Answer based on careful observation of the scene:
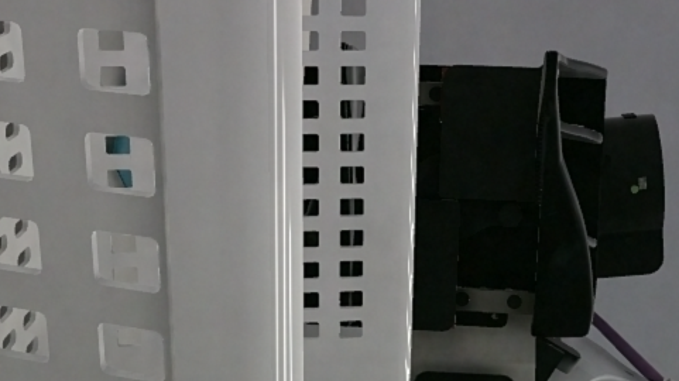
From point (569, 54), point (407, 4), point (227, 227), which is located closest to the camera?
point (227, 227)

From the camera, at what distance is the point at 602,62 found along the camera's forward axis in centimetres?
99.4

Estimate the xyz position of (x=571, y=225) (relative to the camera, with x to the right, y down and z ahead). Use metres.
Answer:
(0.082, 0.012, 0.425)

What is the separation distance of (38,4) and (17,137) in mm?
226

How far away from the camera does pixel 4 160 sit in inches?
12.90

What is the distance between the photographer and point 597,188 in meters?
0.449

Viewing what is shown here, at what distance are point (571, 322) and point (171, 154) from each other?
359 mm

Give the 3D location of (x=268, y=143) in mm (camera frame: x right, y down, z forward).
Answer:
(-6, -4, 104)

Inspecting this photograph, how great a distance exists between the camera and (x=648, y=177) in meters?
0.525

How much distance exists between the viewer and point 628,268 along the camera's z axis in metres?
0.544

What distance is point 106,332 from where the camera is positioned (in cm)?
37.1

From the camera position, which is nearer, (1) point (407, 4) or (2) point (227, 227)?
(2) point (227, 227)

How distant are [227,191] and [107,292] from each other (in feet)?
0.089

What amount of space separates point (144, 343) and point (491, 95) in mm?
167

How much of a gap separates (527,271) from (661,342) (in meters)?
0.532

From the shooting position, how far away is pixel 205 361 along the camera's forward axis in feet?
0.358

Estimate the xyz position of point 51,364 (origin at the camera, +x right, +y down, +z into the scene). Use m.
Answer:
(-0.031, 0.019, 0.130)

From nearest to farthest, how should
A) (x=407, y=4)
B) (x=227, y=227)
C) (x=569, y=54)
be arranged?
(x=227, y=227), (x=407, y=4), (x=569, y=54)

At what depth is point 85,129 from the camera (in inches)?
4.74

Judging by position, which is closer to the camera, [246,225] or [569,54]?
[246,225]

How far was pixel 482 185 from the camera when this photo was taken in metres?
0.460

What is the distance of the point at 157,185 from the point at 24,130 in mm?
233
